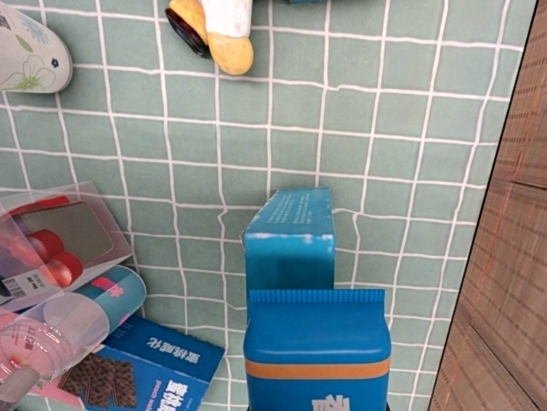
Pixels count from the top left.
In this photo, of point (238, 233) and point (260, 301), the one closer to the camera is point (260, 301).
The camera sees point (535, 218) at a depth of 0.560 m.
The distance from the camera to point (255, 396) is 0.092 m.
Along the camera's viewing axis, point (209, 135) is 0.272 m out.
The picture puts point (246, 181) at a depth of 0.277 m.
